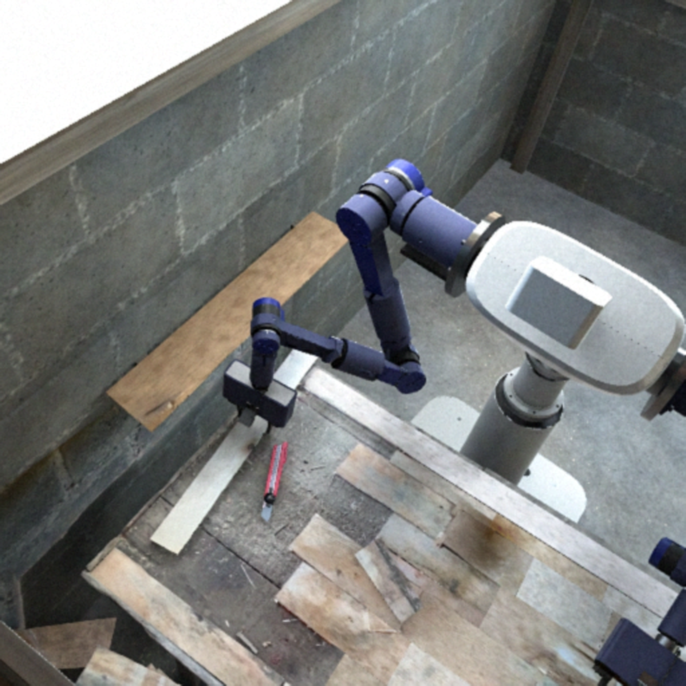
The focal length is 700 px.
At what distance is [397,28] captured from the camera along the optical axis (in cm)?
174.4

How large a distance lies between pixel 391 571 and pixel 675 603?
0.503 m

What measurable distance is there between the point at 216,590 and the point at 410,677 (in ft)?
1.276

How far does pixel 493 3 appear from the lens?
225.6 centimetres

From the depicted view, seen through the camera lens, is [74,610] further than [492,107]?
No

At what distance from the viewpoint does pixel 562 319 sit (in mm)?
891

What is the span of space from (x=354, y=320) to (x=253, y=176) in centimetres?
127.4

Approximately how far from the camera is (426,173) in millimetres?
2589

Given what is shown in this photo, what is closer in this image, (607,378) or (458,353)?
(607,378)

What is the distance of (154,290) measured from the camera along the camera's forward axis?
1.408 metres

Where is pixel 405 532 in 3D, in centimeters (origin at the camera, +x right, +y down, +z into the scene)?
(12.7, 38.7, 142.2)

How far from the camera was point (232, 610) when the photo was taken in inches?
50.80

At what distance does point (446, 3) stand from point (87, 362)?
1.385 meters

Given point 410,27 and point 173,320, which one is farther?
point 410,27

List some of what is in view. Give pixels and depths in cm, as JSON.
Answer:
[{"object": "pale wooden strip", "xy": [228, 450], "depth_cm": 146.2}, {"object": "red utility knife", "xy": [279, 454], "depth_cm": 149.2}]

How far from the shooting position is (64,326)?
1.221 meters

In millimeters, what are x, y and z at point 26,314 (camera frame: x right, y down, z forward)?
(-509, -46, 1120)

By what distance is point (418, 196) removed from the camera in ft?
4.101
